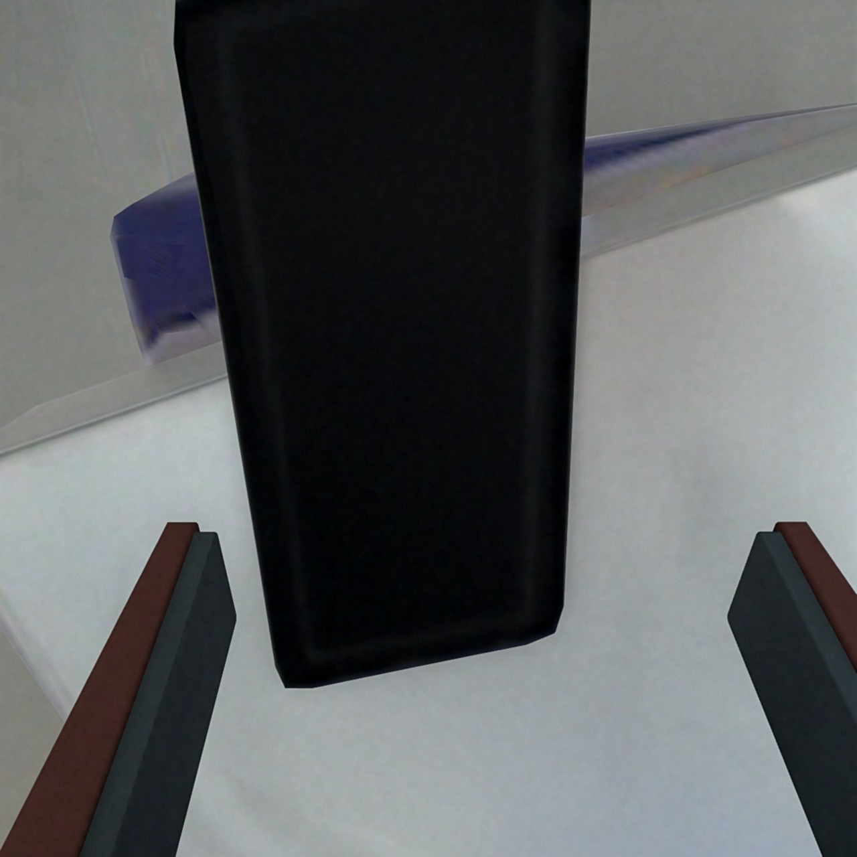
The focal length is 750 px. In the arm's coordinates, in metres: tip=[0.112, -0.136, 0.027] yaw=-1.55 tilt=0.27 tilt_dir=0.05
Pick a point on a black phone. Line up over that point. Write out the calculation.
Black phone: at (431, 282)
Going straight down, the gripper lands at: (472, 457)
Error right in the picture ≈ -0.007 m
Error up in the picture ≈ 0.033 m
Picture right, in the arm's axes = (cos(yaw), sin(yaw)) = (cos(-1.55), sin(-1.55)) = (0.021, -1.000)
Picture up, in the arm's axes = (-sin(yaw), cos(yaw)) = (1.000, 0.021)
Move = error right × picture right + error up × picture up = -0.007 × (0.021, -1.000) + 0.033 × (1.000, 0.021) = (0.033, 0.008) m
Goal = tip + move = (0.112, -0.136) + (0.033, 0.008) = (0.145, -0.128) m
Length of the move = √(0.033² + 0.008²) = 0.034 m
Lined up before the move (within 0.02 m)? 0.034 ≥ 0.02, so no
